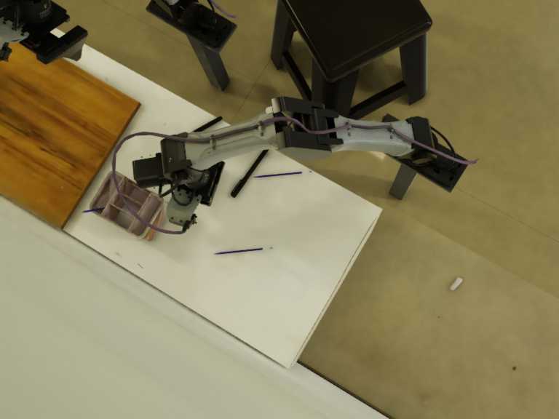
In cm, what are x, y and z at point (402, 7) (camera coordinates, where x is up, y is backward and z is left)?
(46.6, -145.2, -28.3)

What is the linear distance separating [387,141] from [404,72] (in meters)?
0.509

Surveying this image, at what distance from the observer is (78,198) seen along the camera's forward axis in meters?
1.417

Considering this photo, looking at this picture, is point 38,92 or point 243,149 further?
point 38,92

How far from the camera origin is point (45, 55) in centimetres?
105.6

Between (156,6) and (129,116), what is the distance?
0.275 metres

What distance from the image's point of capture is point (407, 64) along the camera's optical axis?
158.7 cm

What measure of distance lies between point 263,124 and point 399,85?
76.1 cm

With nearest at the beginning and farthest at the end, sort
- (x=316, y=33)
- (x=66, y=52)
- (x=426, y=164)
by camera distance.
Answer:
(x=66, y=52), (x=426, y=164), (x=316, y=33)

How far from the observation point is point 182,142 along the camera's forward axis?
3.714 feet

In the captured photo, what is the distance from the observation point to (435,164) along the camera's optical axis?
1365 millimetres

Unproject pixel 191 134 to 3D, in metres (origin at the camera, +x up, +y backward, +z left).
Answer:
(0.135, -1.128, 0.157)

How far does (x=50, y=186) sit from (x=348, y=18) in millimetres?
783

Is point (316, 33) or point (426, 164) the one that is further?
point (316, 33)

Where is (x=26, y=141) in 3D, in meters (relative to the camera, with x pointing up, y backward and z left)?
(0.157, -1.452, 0.584)

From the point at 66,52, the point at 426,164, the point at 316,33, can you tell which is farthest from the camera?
the point at 316,33

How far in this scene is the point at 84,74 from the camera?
1.473m

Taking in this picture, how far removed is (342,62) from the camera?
1.440 metres

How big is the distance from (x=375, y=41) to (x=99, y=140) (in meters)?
0.673

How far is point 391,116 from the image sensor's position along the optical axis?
1.392 metres

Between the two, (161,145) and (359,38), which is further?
(359,38)

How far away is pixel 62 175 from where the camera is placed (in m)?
1.430

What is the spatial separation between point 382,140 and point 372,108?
57.4cm
